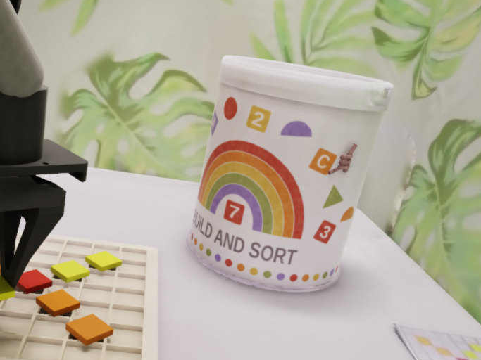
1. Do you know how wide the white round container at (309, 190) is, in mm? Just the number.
162
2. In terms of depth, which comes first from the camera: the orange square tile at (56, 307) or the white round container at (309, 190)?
orange square tile
